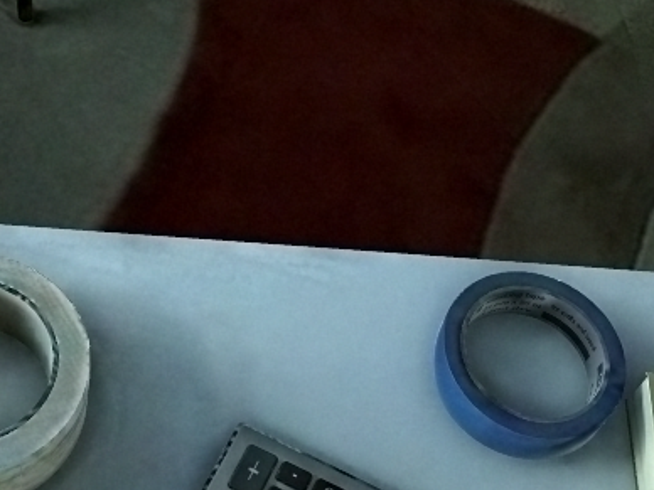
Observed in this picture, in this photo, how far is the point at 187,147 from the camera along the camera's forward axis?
1215mm

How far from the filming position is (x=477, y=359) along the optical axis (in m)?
0.683

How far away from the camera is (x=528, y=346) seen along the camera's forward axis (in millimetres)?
694

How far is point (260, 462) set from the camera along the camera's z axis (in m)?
0.615

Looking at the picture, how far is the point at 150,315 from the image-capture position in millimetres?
661

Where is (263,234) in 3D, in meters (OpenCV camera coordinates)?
(-0.055, -0.009, 1.180)

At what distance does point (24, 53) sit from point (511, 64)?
18.60 inches

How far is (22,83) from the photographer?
1.218m

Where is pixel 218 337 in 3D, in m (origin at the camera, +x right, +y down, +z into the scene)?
(-0.053, 0.046, 0.662)

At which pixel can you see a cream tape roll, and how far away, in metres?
[19, 467], 0.569 metres

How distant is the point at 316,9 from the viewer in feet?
4.374

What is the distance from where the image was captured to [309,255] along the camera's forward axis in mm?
698

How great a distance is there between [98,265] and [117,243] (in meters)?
0.016

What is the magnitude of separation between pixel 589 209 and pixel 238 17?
1.261 ft

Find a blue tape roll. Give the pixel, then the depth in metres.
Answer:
[506,426], 0.638 metres
